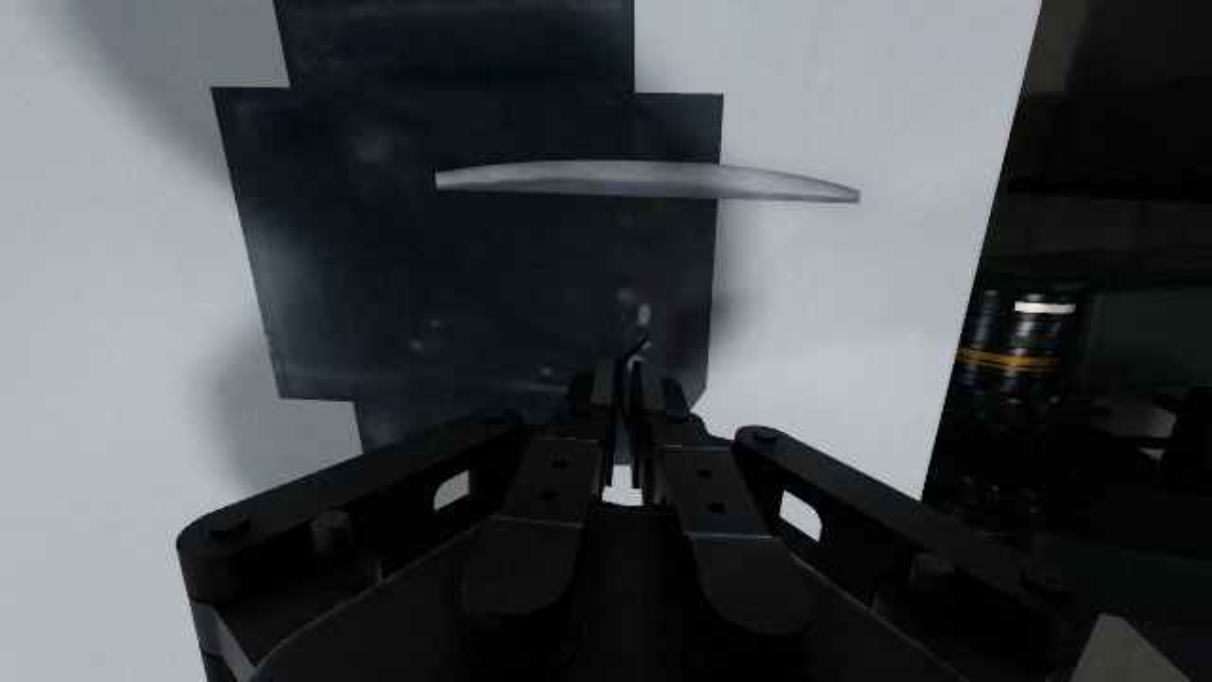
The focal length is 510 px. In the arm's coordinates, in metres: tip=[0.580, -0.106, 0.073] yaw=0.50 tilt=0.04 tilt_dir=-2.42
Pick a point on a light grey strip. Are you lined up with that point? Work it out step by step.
Light grey strip: at (745, 186)
Where the gripper would land: (627, 364)
Error right in the image ≈ 0.032 m
Error up in the image ≈ 0.062 m
Image right, in the arm's axes = (cos(yaw), sin(yaw)) = (cos(0.50), sin(0.50)) = (0.878, 0.479)
Image up, in the arm's axes = (-sin(yaw), cos(yaw)) = (-0.479, 0.878)
Move = error right × image right + error up × image up = 0.032 × (0.878, 0.479) + 0.062 × (-0.479, 0.878) = (-0.002, 0.070) m
New position = tip + move = (0.580, -0.106) + (-0.002, 0.070) = (0.578, -0.036) m
Distance to move = √((-0.002)² + 0.070²) = 0.070 m
Lined up (within 0.02 m)? 0.070 ≥ 0.02, so no
